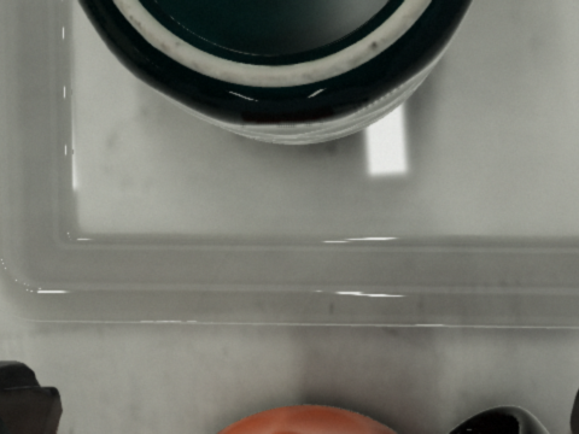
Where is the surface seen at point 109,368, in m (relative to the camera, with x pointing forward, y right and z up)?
(0.250, -0.054, -0.045)

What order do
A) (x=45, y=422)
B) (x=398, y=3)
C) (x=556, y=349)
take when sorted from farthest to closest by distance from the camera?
1. (x=556, y=349)
2. (x=398, y=3)
3. (x=45, y=422)

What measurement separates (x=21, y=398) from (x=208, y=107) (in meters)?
0.064

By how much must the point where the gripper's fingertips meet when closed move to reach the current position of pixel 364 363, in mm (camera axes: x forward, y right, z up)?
(113, 18, -21)

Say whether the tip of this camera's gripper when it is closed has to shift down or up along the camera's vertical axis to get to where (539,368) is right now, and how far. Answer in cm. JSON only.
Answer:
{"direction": "down", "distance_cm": 2.2}

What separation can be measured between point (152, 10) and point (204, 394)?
5.21 inches

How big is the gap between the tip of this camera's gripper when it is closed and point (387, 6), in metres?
0.065

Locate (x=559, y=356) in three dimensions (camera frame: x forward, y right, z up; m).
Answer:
(0.242, 0.078, -0.040)

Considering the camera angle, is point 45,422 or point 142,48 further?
point 142,48

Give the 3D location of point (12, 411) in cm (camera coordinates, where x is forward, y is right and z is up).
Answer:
(11.6, -3.8, -2.7)

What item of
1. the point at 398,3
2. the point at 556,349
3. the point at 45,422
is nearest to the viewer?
the point at 45,422

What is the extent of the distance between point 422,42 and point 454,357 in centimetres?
12.0

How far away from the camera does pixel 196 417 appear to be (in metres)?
0.250

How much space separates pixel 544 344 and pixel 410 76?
119 mm

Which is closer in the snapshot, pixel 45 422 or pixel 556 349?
pixel 45 422

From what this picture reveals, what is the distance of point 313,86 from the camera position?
0.498ft

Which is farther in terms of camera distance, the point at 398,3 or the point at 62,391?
the point at 62,391

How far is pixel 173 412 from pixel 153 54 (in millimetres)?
132

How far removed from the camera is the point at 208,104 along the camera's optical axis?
0.155 m

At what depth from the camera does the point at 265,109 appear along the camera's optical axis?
0.505ft

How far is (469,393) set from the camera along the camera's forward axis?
245 mm

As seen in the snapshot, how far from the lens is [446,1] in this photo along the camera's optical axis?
0.491ft

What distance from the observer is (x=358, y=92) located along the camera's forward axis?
6.03 inches

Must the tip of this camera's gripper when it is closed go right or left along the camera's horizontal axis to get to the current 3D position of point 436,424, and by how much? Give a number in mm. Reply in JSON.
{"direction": "right", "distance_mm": 39}

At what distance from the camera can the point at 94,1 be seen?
0.154 m

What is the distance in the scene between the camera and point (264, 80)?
0.495 feet
